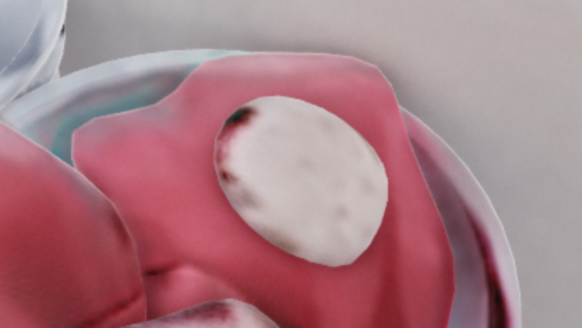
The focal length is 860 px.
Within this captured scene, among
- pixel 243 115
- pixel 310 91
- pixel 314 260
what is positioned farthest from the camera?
pixel 310 91

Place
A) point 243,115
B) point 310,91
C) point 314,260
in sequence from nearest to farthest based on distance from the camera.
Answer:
point 314,260 → point 243,115 → point 310,91

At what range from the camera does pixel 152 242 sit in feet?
1.54

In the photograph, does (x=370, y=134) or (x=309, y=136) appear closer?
(x=309, y=136)

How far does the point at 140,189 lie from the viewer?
0.48 metres

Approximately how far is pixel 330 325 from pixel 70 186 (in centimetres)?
15.4

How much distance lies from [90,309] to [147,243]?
64 millimetres

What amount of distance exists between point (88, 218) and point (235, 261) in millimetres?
80

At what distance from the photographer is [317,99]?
1.708 ft

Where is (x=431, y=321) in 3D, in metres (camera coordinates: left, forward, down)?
(-0.069, 0.443, 0.078)

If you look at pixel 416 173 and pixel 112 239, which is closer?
pixel 112 239

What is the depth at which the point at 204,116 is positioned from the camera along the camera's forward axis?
514 millimetres

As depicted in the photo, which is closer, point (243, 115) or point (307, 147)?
point (307, 147)

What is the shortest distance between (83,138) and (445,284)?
0.23 metres

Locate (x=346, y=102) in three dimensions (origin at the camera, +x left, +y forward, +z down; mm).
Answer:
(-33, 517, -37)

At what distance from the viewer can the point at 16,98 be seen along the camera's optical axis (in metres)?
0.55

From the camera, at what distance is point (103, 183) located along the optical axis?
49.1 cm

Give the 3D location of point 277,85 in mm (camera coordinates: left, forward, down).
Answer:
(9, 530, -48)

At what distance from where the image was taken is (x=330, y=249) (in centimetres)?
43.3

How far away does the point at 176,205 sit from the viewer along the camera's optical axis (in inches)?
18.63

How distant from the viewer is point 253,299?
0.44 m

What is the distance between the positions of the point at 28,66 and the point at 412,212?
25.2 cm

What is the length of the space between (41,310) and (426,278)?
0.639 feet
